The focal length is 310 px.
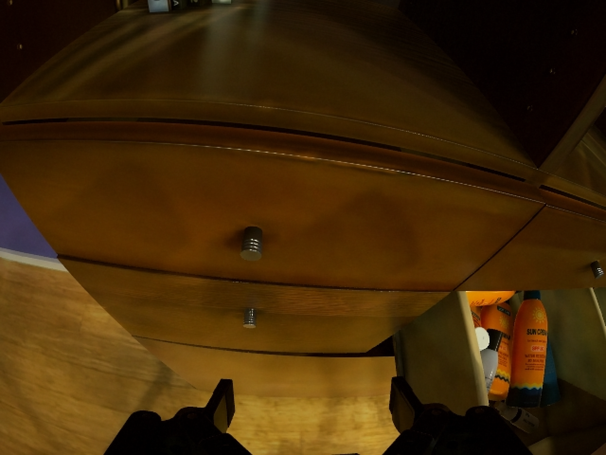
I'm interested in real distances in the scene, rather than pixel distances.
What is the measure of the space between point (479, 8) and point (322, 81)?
0.195 meters

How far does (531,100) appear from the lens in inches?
6.08

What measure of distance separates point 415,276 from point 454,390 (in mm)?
143

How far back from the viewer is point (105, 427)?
0.789 m

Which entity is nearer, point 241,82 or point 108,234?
point 241,82

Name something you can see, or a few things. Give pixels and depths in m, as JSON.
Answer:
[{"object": "orange bottle", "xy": [527, 363], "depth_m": 0.330}, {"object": "wooden panel", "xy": [364, 369], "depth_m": 0.518}, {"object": "wooden drawer", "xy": [229, 324], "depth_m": 0.308}]

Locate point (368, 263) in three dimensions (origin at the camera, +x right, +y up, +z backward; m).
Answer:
(0.045, -0.025, -0.206)

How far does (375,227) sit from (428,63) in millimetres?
161

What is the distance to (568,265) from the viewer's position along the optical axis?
226mm

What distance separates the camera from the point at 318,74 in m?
0.159

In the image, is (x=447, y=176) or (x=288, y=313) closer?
(x=447, y=176)

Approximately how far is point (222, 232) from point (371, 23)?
26.6 centimetres

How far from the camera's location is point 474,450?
90 mm

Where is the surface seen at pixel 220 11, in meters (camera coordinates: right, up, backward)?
(-0.074, 0.191, -0.219)

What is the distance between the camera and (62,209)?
154 millimetres

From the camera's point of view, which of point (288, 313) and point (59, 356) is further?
point (59, 356)

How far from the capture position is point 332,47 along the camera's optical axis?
0.632ft

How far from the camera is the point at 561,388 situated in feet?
1.065
